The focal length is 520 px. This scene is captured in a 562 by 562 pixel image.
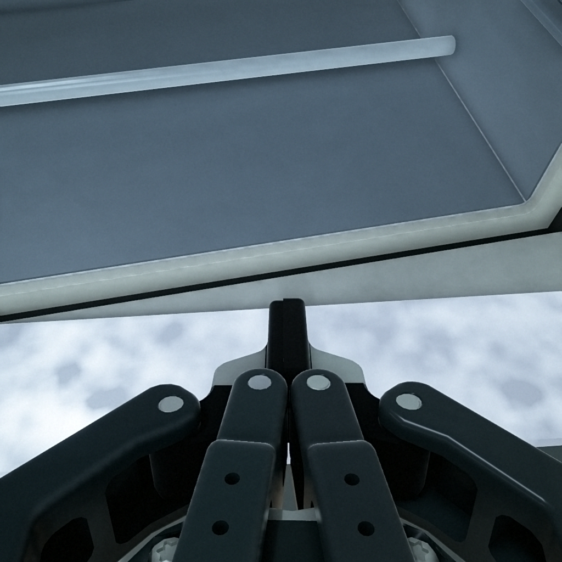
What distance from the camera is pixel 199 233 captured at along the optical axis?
0.639 feet

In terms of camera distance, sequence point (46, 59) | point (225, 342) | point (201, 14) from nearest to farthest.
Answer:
point (225, 342), point (46, 59), point (201, 14)

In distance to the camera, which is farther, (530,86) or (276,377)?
(530,86)

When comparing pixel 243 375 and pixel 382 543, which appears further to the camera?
pixel 243 375

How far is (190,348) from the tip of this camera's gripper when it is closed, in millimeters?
32

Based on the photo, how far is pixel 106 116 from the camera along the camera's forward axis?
233 mm

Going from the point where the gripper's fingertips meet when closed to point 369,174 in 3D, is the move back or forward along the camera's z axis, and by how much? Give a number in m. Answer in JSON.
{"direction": "forward", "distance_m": 0.056}

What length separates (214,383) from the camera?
0.397 feet

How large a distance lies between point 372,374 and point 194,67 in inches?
6.00

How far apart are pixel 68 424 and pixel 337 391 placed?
8.4cm

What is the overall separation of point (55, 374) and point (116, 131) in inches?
4.59

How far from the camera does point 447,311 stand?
0.17 metres

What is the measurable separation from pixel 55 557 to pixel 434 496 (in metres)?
0.08

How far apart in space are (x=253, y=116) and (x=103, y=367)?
13.2cm

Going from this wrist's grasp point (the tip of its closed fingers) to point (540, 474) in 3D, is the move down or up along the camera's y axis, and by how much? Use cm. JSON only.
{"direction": "down", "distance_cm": 2.0}

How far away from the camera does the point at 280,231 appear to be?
0.642 feet

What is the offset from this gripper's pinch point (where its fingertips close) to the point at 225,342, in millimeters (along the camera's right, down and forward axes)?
(-19, 6, 7)

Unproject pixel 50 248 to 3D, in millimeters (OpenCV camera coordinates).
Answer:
(-84, -12, 190)

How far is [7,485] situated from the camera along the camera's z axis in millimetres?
88

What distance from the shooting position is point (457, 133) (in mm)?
228

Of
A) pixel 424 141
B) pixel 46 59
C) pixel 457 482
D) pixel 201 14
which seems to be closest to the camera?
pixel 457 482

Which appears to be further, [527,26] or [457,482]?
[527,26]

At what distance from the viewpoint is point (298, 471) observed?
11.8cm

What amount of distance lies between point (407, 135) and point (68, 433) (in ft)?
0.58

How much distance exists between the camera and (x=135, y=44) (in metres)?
0.27

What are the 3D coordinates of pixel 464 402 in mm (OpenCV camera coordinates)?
(53, 35, 150)

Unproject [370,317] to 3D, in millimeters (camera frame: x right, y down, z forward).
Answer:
(29, 12, 170)
